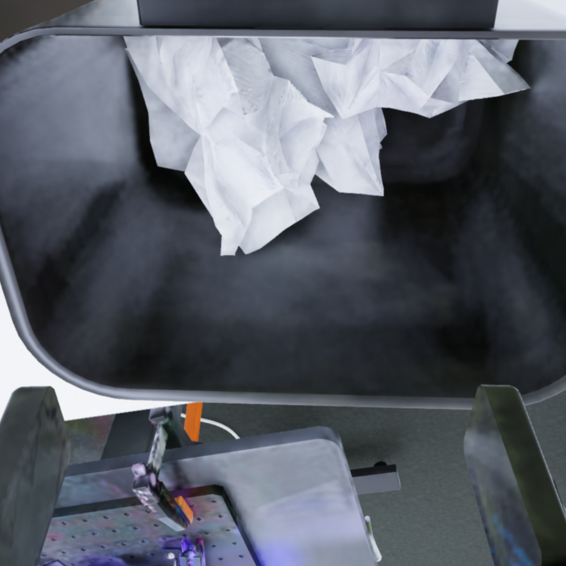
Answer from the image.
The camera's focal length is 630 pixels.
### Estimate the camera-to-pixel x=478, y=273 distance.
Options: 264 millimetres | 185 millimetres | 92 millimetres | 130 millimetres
264 millimetres

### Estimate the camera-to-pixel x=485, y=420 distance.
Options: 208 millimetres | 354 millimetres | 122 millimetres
122 millimetres

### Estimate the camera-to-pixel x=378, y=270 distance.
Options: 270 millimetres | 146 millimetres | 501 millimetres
270 millimetres

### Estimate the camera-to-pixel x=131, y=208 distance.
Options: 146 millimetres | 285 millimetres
285 millimetres

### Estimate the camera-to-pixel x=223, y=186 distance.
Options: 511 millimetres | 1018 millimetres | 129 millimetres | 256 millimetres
256 millimetres

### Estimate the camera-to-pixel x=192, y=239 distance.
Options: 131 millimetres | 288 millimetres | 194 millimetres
288 millimetres

